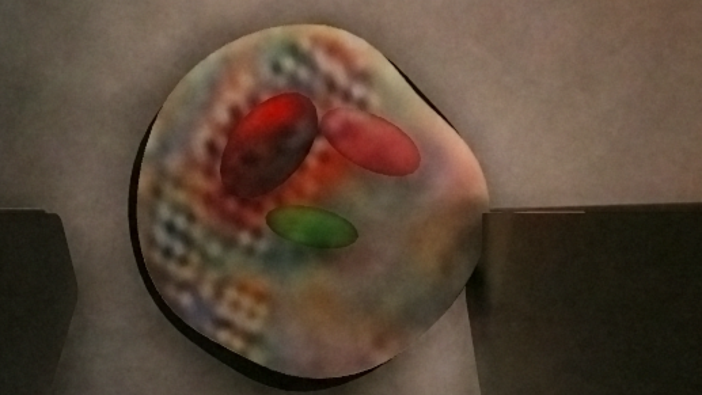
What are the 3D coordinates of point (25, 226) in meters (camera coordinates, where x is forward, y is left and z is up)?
(0.078, 0.028, -0.002)

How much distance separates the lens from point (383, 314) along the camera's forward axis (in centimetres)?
8.5

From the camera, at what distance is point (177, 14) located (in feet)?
0.350

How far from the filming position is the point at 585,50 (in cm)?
10.6

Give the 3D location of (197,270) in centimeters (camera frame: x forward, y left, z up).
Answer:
(8.4, 1.4, -0.7)

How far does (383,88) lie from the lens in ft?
0.273

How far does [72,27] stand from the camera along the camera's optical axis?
0.339 ft

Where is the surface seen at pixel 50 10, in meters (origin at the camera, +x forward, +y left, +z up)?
(0.102, 0.034, 0.021)

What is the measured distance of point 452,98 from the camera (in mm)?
110

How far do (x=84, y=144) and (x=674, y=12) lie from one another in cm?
7.0

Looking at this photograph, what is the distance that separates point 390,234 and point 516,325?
0.057 ft

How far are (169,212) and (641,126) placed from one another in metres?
0.056

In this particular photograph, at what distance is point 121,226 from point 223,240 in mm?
30

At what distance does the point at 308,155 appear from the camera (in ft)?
0.274

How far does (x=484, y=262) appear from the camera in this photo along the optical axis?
0.084m

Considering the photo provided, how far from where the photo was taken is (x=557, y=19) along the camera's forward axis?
0.106m

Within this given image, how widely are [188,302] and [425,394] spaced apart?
3.8 cm
